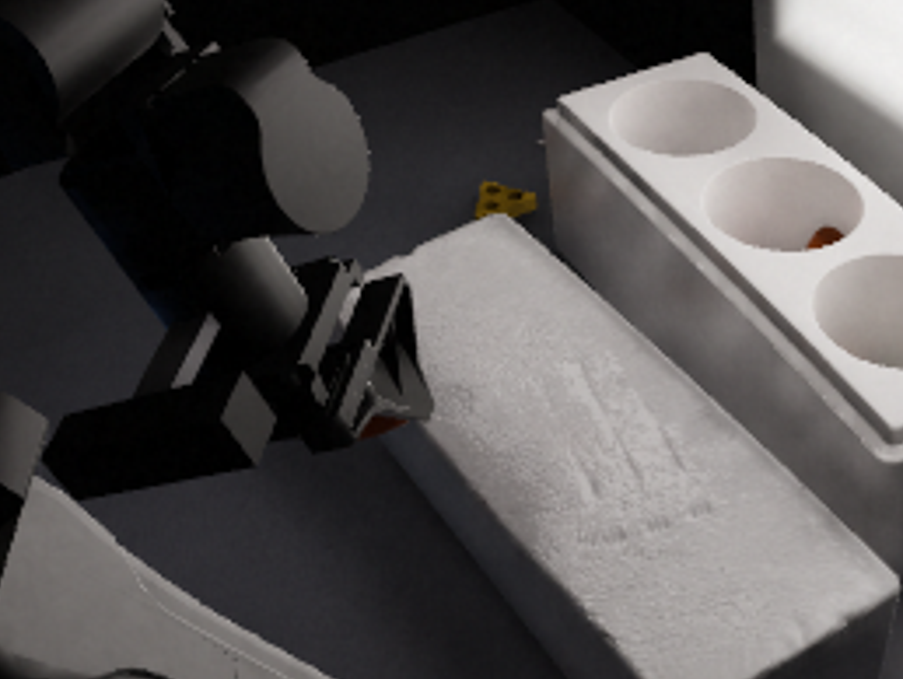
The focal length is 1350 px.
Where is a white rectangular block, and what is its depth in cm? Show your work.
Location: (526, 435)
Edges: (491, 580), (717, 405)
Size in the image = √((717 - 491)² + (580 - 405)²) = 286 px
Real size ≈ 16.0 cm
Distance = focal length × real size / size in the image = 1350 × 16.0 / 286 = 75.5 cm
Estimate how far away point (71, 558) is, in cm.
33.4
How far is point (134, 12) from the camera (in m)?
0.490
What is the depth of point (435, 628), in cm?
75.9
